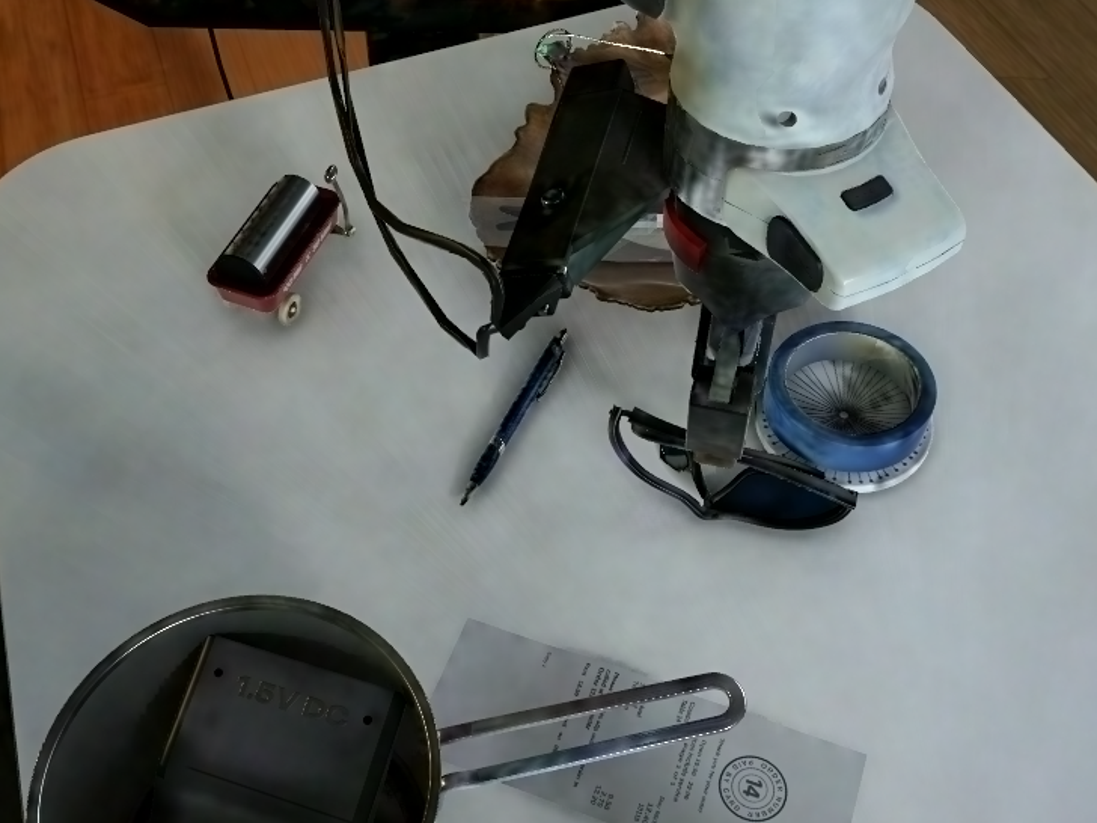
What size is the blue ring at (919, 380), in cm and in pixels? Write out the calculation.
Real span: about 9.4 cm
Edge pixels: (768, 369), (929, 423)
Span in the image = sqrt((929 - 768)^2 + (423 - 369)^2) = 170 px
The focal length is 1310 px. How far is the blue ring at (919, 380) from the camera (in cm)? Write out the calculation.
Depth = focal length * real span / span in the image = 1310 * 9.4 / 170 = 72.4 cm
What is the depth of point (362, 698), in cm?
58.6
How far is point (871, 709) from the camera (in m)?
0.67
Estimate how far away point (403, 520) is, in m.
0.75
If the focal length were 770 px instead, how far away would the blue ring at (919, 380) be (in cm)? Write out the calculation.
Depth = focal length * real span / span in the image = 770 * 9.4 / 170 = 42.6 cm
